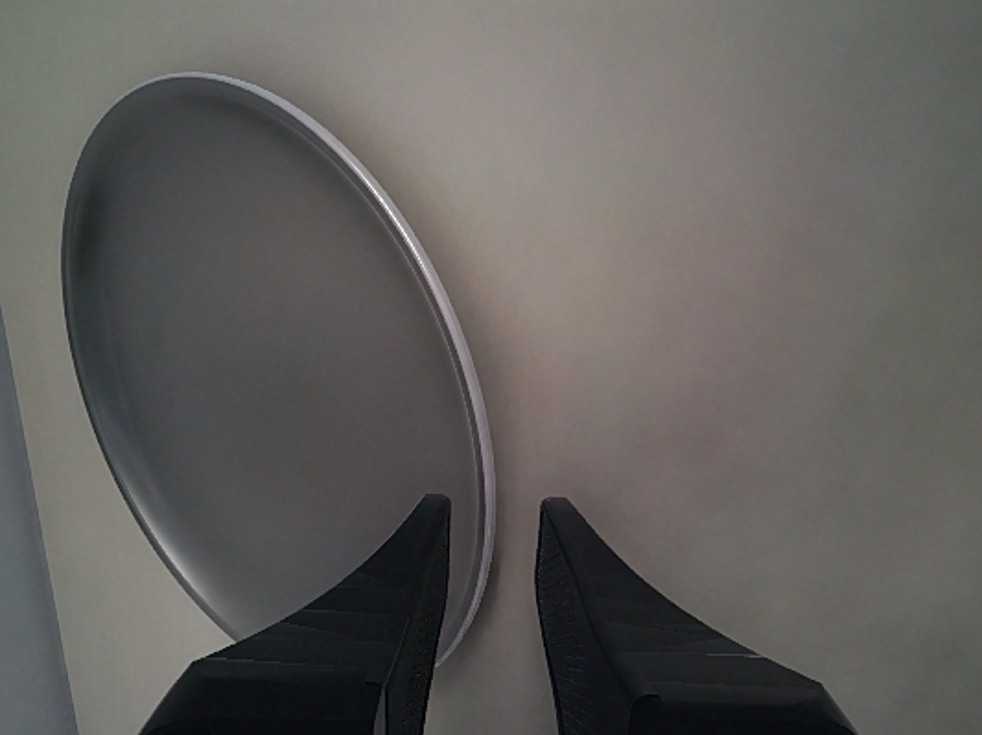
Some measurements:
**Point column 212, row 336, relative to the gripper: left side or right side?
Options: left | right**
left

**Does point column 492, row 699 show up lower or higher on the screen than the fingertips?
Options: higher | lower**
lower

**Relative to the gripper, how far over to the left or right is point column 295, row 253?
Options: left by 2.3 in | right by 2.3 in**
left by 2.3 in

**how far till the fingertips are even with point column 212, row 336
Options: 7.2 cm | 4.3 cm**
7.2 cm

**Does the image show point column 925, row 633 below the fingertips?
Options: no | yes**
yes

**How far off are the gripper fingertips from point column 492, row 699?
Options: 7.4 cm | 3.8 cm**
7.4 cm

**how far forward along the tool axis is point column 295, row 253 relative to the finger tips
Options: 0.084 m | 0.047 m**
0.047 m

